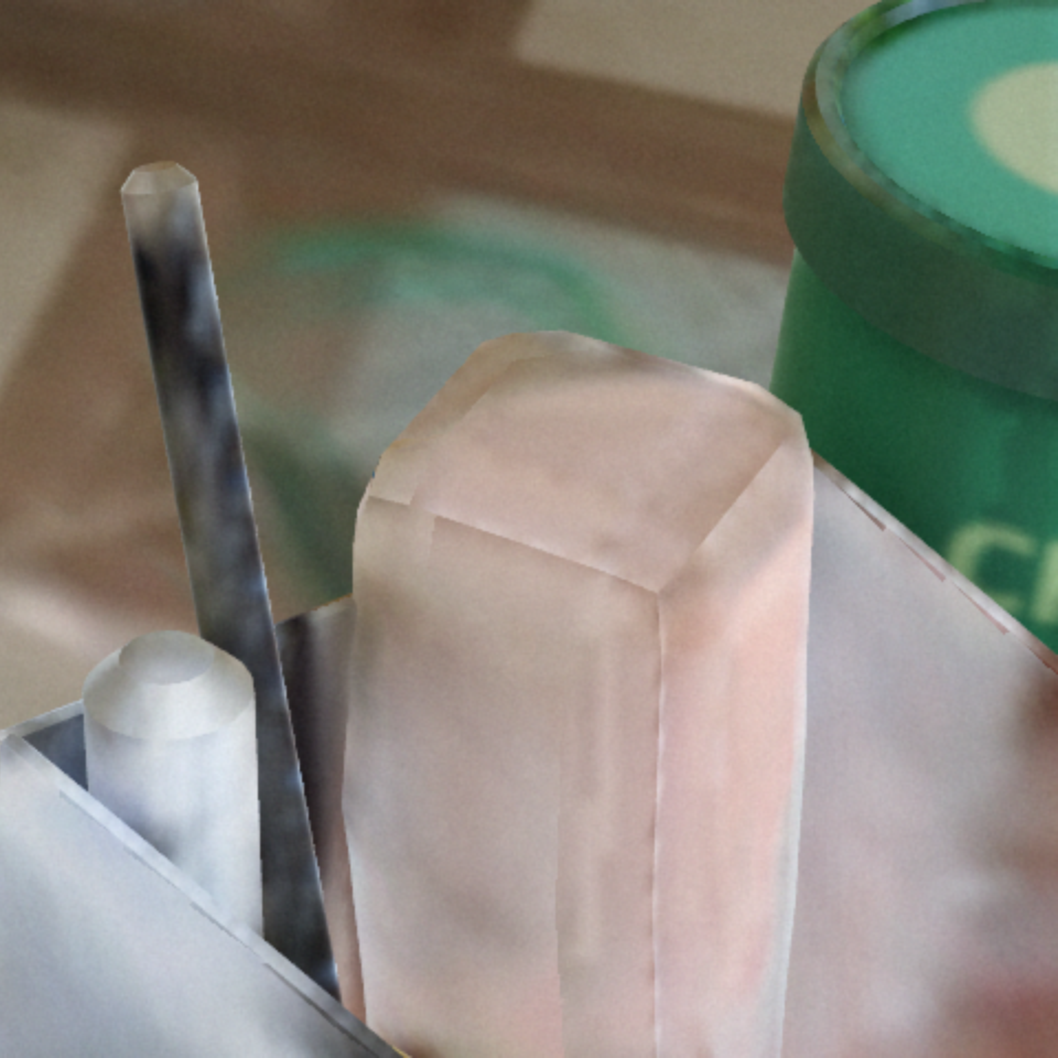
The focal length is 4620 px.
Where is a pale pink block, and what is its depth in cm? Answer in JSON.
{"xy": [666, 616], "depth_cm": 44.7}
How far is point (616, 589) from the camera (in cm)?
44.7
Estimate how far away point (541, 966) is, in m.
0.47
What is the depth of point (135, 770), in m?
0.44
